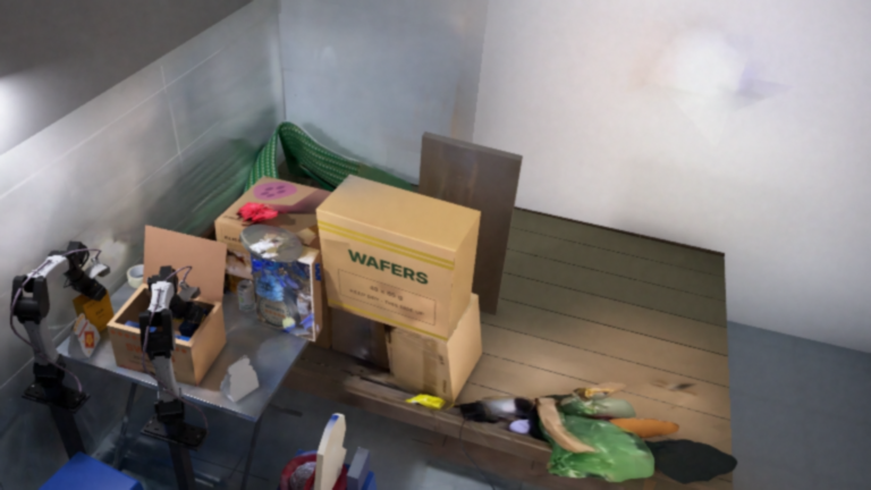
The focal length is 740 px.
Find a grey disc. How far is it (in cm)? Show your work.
Position in the image: (290, 246)
Opposite edges: (239, 238), (302, 248)
Span in pixels = √((302 - 239)² + (248 - 238)²) = 64 px
Physical span ≈ 23.8 cm
Distance = focal length · physical span / span in pixels = 740 · 23.8 / 64 = 275.2 cm
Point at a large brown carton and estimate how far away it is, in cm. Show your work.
Position in the image: (399, 279)
Opposite edges: (319, 236), (472, 279)
Span in pixels = √((472 - 319)² + (279 - 236)²) = 159 px
Physical span ≈ 56.0 cm
Distance = focal length · physical span / span in pixels = 740 · 56.0 / 159 = 260.6 cm
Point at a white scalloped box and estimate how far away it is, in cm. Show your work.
Position in the image: (238, 373)
Opposite edges: (221, 391), (253, 369)
Span in pixels = √((253 - 221)² + (391 - 369)²) = 39 px
Physical span ≈ 13.8 cm
Distance = focal length · physical span / span in pixels = 740 · 13.8 / 39 = 261.8 cm
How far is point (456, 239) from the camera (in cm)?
233.9
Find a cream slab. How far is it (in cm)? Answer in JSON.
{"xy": [333, 436], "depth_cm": 233.2}
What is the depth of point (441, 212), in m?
2.45
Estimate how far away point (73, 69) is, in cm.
245.9
